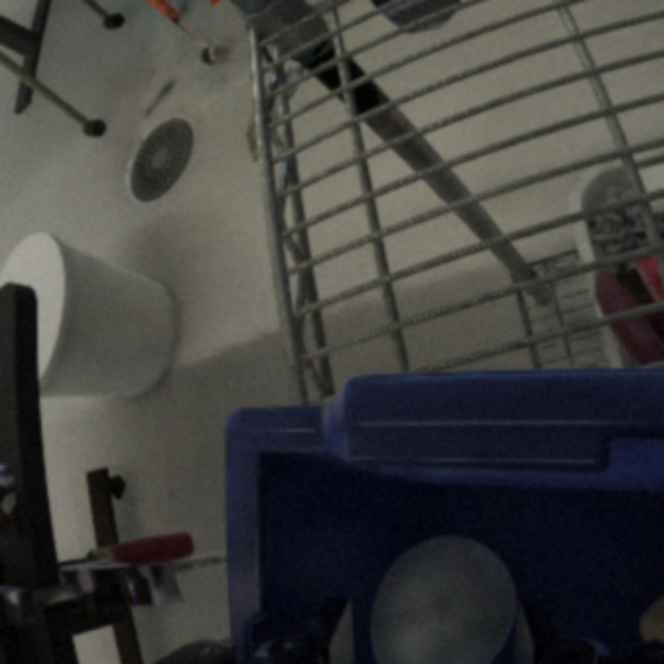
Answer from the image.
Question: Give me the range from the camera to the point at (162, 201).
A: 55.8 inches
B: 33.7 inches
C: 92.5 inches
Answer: A

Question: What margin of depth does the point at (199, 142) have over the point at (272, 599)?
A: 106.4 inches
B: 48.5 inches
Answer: B

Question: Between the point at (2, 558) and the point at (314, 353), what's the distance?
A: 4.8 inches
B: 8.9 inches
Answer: B

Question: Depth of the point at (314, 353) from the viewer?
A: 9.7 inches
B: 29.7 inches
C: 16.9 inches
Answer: A

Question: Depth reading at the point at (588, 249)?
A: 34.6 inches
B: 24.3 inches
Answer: B

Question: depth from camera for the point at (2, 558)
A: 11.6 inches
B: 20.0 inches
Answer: A

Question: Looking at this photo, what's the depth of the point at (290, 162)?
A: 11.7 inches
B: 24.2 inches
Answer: A

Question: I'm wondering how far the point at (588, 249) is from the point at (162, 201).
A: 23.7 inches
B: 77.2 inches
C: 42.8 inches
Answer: C

